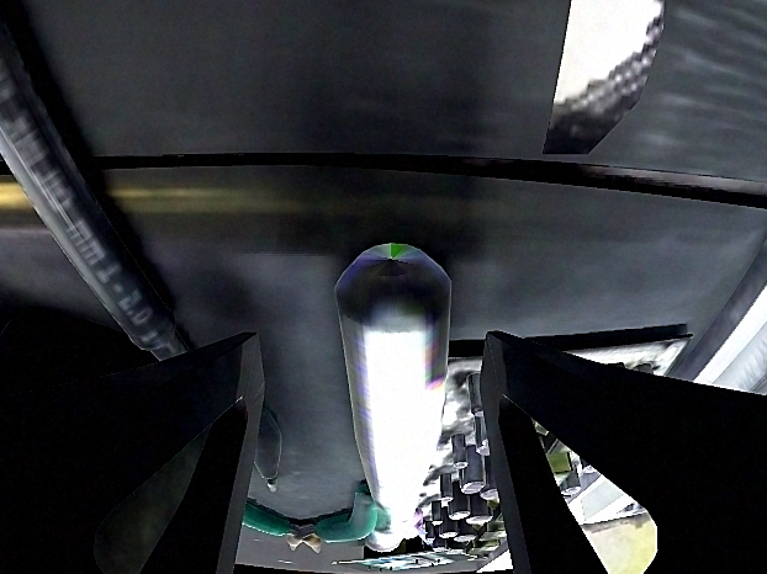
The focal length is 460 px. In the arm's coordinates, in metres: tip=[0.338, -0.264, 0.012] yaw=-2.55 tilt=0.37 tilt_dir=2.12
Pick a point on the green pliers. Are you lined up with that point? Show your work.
Green pliers: at (366, 519)
Spot straight below the gripper: (373, 322)
Offset right in the picture ≈ -0.001 m
Offset up in the picture ≈ -0.121 m
Picture right, in the arm's axes = (cos(yaw), sin(yaw)) = (cos(-2.55), sin(-2.55)) = (-0.830, -0.558)
Picture up, in the arm's axes = (-sin(yaw), cos(yaw)) = (0.558, -0.830)
Move = offset right * picture right + offset up * picture up = -0.001 * (-0.830, -0.558) + (-0.121) * (0.558, -0.830) = (-0.067, 0.101) m
Goal = tip + move = (0.338, -0.264) + (-0.067, 0.101) = (0.271, -0.163) m
Length of the move = sqrt((-0.067)^2 + 0.101^2) = 0.121 m
Lined up (within 0.02 m)? 0.121 >= 0.02, so no
